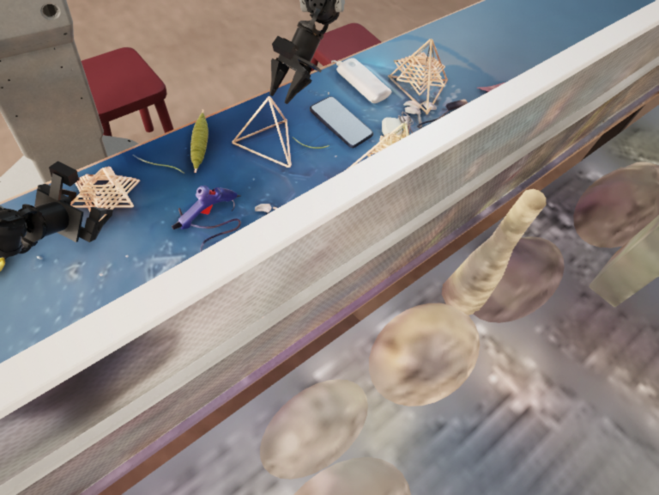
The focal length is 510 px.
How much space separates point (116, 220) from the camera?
1054 mm

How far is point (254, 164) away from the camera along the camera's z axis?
118.5cm

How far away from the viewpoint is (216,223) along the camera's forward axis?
1.08 metres

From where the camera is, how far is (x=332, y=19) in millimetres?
1114

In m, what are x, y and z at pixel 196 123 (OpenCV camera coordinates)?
(-0.310, -0.290, 1.186)

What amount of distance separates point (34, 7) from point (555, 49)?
1.45 m

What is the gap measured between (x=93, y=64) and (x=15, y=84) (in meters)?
0.91

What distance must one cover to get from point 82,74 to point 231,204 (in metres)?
0.42

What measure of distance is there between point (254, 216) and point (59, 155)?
52.2 cm

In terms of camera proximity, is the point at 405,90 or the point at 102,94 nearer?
the point at 405,90

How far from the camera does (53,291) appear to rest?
95.3cm

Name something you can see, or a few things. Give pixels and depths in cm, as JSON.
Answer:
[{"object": "hot glue gun", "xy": [198, 207], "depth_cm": 103.7}, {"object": "white power bank", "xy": [354, 76], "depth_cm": 135.9}, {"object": "stick pyramid", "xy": [272, 101], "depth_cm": 113.0}, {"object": "black phone", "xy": [329, 110], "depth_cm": 130.2}]

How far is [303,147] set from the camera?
1.24 metres

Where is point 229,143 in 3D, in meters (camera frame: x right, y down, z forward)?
(-0.238, -0.247, 1.209)

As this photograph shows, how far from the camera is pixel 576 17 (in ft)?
5.67

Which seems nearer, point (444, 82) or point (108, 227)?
point (108, 227)

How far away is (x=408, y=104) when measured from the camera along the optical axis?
4.452ft

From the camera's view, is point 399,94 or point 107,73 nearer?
point 399,94
